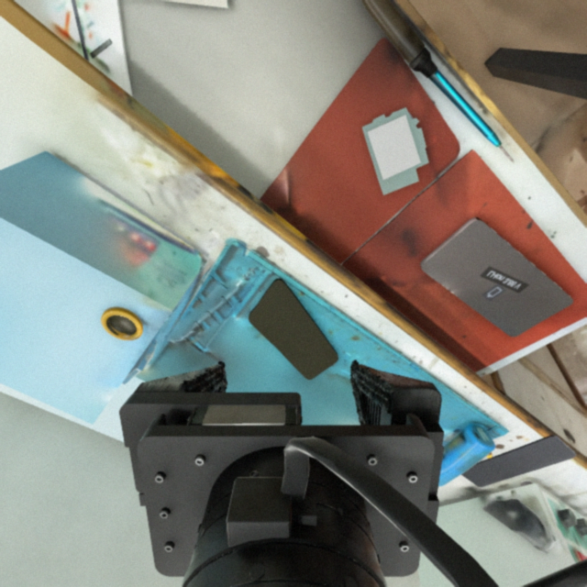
Work out how far the black phone screen near <280, 311> is from the camera's viewpoint.
=> 36.1 centimetres
Check whether the distance from the camera to the blue cylinder near <459, 456> exceeds 110 centimetres. True or false?
=> False
Tell me how much more distant the yellow tape roll near <118, 327> is than the surface at <364, 409>.
=> 9.1 centimetres
Check if the surface at <279, 403> is closer to camera than the red mat near <318, 176>. True or false?
=> True
